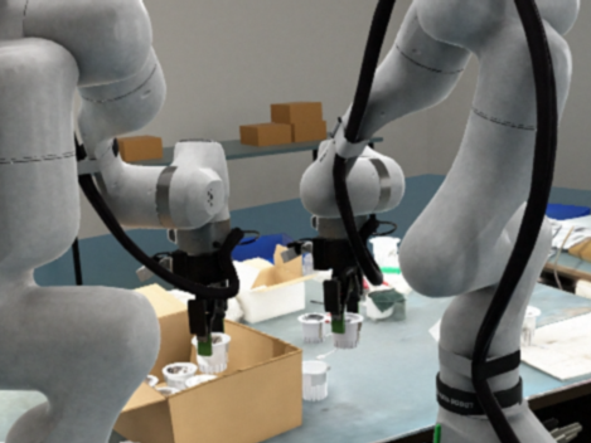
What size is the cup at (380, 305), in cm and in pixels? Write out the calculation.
Actual span ~ 9.2 cm
Edges: (366, 305), (406, 305)
Apparent span = 406 - 366 = 40 px
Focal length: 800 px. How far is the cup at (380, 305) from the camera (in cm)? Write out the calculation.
Depth = focal length * actual span / apparent span = 800 * 9.2 / 40 = 184.0 cm
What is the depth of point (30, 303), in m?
0.811
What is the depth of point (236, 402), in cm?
127.6
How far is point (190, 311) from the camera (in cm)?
126.9
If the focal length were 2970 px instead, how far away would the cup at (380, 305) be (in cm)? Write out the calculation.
Depth = focal length * actual span / apparent span = 2970 * 9.2 / 40 = 683.1 cm
